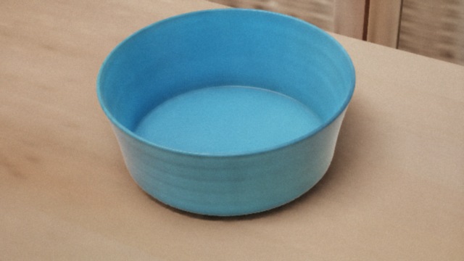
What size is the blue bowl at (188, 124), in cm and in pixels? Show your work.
True size ≈ 11.0 cm
Edge pixels: (103, 112), (345, 112)
Apparent size = 345 - 103 = 242 px
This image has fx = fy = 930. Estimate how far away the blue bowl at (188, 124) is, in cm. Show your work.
Depth = focal length · true size / apparent size = 930 · 11.0 / 242 = 42.3 cm
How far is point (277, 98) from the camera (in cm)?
47.8
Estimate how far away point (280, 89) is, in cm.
48.0
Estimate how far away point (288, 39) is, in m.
0.465
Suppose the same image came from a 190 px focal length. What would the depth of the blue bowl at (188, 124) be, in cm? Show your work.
Depth = focal length · true size / apparent size = 190 · 11.0 / 242 = 8.6 cm
